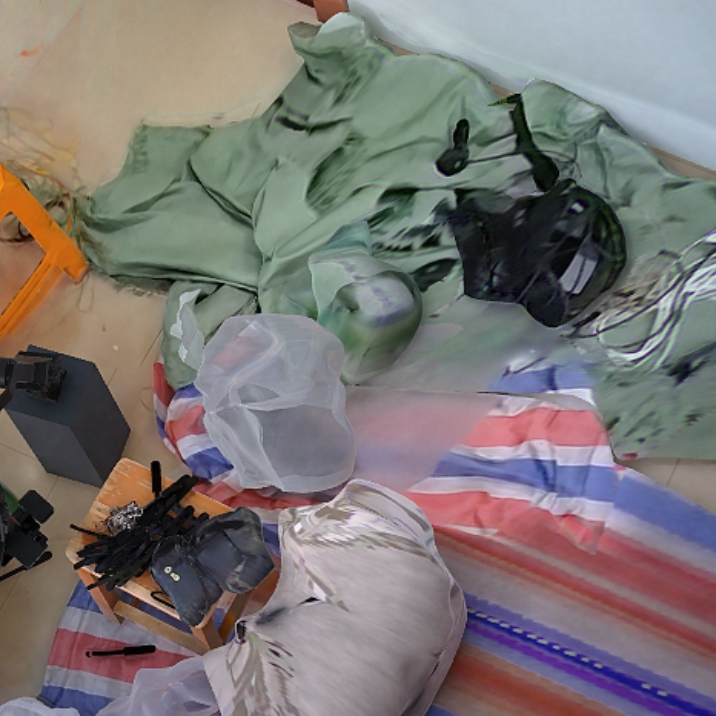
Question: What's the distance to the dark pouch @ [200, 563] from the camera position? Use meters. A rough figure will do.
Answer: ~4.5 m

Question: Less than 10 m between the lens and the black bag @ [555, 255]?
Answer: Yes

Question: The spot at pixel [363, 288] — depth? Use meters. A rough figure will do.
Answer: ~4.8 m

Question: Are the camera and the spot at pixel [698, 334] separated by more than 3 m?
Answer: Yes

Question: Work out how far the spot at pixel [524, 553] is from the camera's viewpoint. Use meters. A rough figure will do.
Answer: ~4.9 m

Question: Could you work out the distance between the black bag @ [555, 255] and the spot at pixel [524, 553]? Use meters. A rough figure will do.
Answer: ~0.6 m

